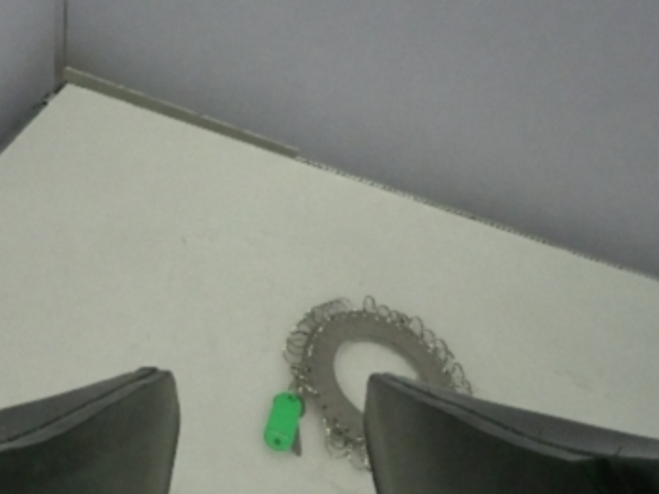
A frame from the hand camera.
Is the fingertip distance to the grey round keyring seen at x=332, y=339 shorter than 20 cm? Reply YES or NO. NO
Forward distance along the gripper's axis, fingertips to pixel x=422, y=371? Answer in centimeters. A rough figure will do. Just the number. 25
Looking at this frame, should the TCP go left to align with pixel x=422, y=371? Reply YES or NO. NO
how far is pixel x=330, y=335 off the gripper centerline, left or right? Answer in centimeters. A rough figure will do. right 6
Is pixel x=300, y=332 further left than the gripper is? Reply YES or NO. NO
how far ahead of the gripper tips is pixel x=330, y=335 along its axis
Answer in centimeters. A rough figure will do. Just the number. 27
